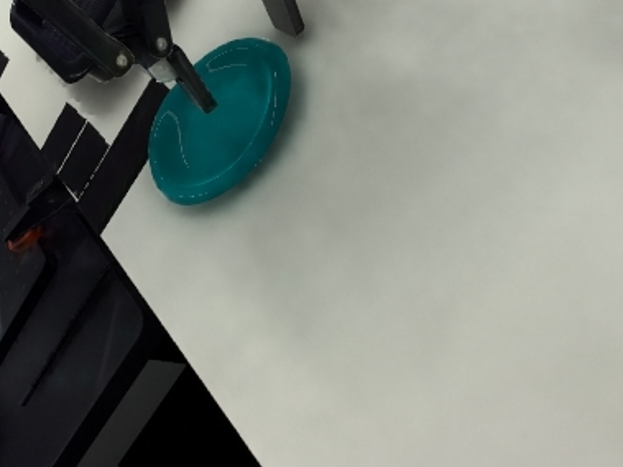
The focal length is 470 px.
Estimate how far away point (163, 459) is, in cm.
108.0
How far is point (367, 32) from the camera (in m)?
0.219
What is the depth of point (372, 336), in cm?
18.1
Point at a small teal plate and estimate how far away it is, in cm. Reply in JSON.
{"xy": [214, 152], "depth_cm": 26.2}
